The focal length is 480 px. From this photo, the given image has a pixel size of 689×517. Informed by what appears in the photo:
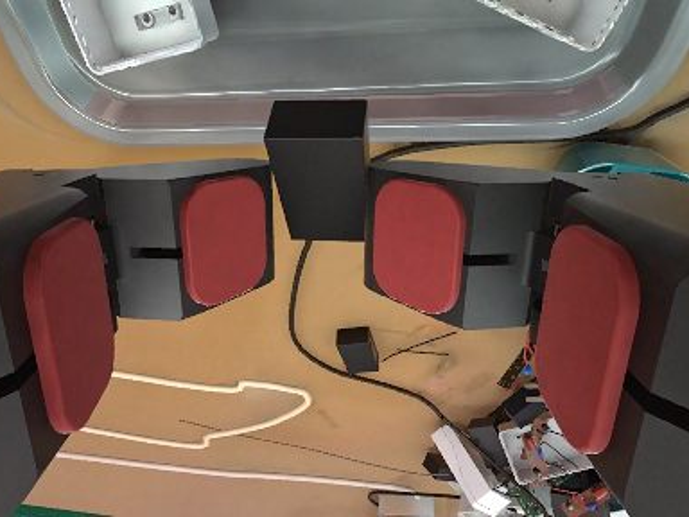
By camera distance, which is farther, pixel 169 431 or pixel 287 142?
pixel 169 431

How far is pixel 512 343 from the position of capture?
1.379ft

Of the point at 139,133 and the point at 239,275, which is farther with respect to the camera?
the point at 139,133

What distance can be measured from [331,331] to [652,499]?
35.5cm

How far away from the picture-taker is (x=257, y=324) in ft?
1.35

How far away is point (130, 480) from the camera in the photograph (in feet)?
2.43

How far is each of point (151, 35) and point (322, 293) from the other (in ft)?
0.73

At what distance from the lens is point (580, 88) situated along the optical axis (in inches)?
9.56

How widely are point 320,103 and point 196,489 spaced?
0.78 meters

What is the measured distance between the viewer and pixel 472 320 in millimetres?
124

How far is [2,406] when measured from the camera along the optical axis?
63 millimetres

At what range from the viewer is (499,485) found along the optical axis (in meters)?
0.48

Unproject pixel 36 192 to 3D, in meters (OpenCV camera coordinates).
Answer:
(-0.058, -0.012, 0.087)

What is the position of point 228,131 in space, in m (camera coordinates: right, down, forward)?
(-0.062, -0.067, 0.250)

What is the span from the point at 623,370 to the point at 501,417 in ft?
1.52

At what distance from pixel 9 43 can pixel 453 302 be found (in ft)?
0.77

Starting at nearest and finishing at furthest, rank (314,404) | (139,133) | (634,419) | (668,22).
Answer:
(634,419), (668,22), (139,133), (314,404)

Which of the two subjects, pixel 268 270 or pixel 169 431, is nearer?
pixel 268 270

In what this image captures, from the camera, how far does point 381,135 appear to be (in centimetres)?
25.0

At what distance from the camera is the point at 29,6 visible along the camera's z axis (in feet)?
0.70

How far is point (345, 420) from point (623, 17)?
1.496ft

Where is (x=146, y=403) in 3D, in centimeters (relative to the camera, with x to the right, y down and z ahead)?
(-22.7, 16.5, 53.4)

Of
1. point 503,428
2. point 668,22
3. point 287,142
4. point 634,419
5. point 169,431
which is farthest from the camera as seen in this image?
point 169,431
